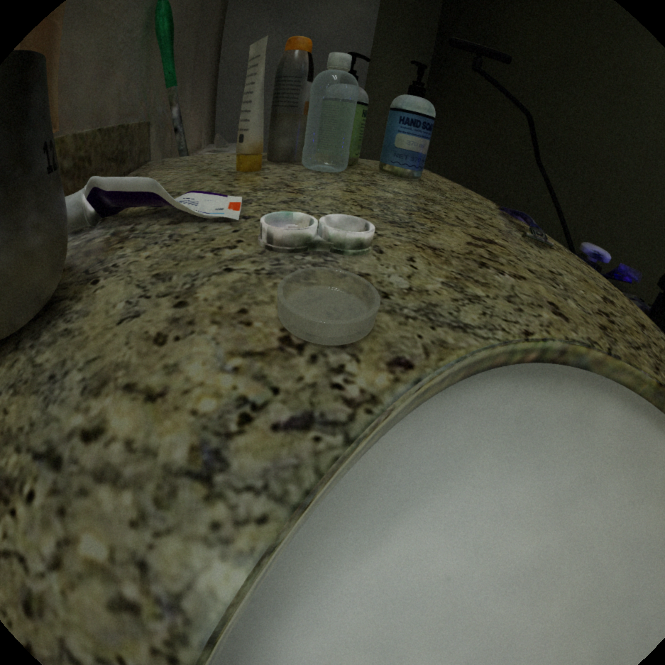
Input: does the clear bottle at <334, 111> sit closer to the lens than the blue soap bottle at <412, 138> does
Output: Yes
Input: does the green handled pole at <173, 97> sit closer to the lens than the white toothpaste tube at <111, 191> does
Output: No
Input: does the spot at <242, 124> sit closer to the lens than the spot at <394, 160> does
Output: Yes
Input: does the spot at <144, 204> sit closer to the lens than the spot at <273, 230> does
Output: No
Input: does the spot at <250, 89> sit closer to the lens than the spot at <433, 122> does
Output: Yes
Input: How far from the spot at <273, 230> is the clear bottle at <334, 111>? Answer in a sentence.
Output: In the real scene, the clear bottle at <334, 111> and the spot at <273, 230> are separated by 25.6 centimeters, point to point.
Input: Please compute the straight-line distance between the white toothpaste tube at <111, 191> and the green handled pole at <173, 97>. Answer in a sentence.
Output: The segment joining the white toothpaste tube at <111, 191> and the green handled pole at <173, 97> has a length of 38.9 centimeters.
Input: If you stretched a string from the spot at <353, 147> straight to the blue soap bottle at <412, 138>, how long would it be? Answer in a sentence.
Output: The blue soap bottle at <412, 138> lies at a distance from the spot at <353, 147> of about 8.6 centimeters.
